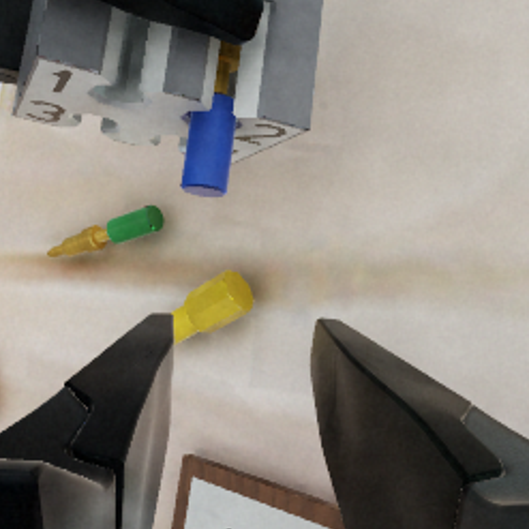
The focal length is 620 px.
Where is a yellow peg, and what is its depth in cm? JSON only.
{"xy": [187, 320], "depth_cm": 19.1}
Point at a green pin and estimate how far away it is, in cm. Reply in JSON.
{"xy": [116, 232], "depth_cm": 22.2}
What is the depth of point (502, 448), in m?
0.065
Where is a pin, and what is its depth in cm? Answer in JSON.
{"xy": [206, 183], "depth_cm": 12.3}
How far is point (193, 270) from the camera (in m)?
0.208
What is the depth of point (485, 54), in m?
0.164
